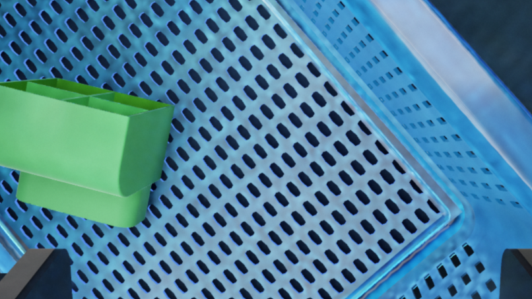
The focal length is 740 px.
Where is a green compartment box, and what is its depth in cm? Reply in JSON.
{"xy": [38, 121], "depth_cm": 30.4}
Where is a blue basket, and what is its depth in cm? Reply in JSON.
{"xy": [436, 66], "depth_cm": 23.9}
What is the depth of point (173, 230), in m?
0.369
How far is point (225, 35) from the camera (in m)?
0.352
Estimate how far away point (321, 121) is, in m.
0.347
